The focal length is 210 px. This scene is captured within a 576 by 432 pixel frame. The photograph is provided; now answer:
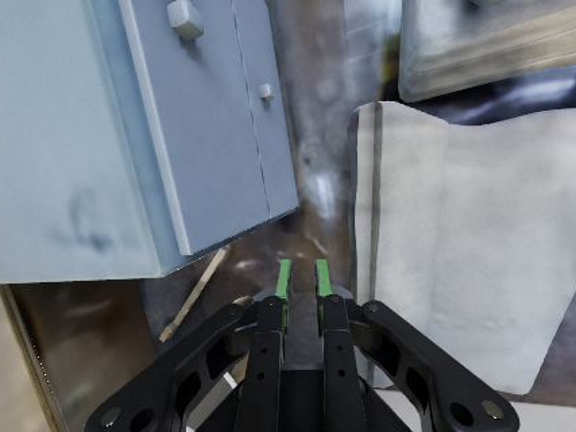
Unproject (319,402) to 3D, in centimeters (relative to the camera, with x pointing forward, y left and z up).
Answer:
(6.8, -1.1, -6.2)

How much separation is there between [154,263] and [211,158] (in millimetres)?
42

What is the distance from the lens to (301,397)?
7.0 centimetres

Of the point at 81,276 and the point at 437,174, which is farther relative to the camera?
the point at 437,174

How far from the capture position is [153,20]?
0.224 ft

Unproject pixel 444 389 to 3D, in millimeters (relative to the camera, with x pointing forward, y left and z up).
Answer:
(64, -53, -57)

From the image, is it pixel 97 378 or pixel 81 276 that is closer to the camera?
pixel 81 276

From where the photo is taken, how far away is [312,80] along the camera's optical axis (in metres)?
0.17

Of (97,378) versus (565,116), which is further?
(97,378)

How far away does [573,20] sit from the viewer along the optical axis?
0.08 meters

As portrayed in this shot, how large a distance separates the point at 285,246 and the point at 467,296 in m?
0.15

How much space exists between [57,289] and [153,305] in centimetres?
9.0

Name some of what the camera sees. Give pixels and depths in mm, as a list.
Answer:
- towel (505, 282): 121 mm
- toothbrush (185, 308): 258 mm

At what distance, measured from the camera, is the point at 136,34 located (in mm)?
64

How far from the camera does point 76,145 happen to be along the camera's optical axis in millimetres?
69

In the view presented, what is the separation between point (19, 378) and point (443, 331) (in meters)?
0.36

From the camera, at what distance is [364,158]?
0.12 metres

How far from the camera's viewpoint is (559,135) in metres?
0.10
